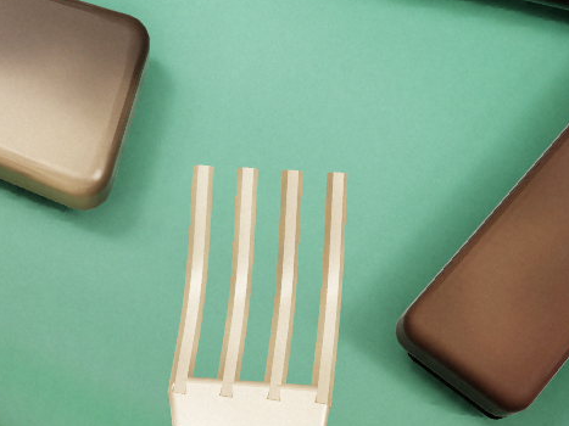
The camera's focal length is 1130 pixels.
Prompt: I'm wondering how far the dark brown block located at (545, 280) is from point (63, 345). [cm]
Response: 12.8 centimeters.

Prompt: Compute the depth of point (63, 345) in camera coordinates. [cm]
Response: 30.0 centimeters.

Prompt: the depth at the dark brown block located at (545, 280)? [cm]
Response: 29.6 centimeters.

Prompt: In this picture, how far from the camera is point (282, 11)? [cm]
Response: 33.7 centimeters.

